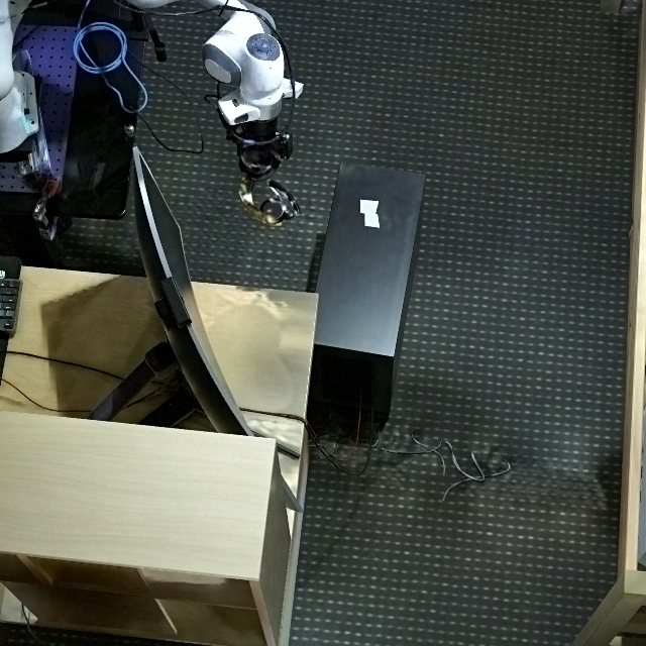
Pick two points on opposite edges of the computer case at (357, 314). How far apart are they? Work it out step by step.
Real size ≈ 65.0 cm
Endpoints: (342, 404), (384, 168)
Size in pixels = √((384 - 342)² + (404 - 168)²) = 240 px
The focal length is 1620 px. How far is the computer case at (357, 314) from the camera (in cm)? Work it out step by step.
Distance from the camera = focal length × real size / size in pixels = 1620 × 65.0 / 240 = 438.8 cm
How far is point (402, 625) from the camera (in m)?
4.217
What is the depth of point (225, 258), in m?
4.600
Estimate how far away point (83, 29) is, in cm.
401.0
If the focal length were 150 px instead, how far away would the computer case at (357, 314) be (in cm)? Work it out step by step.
Distance from the camera = focal length × real size / size in pixels = 150 × 65.0 / 240 = 40.6 cm
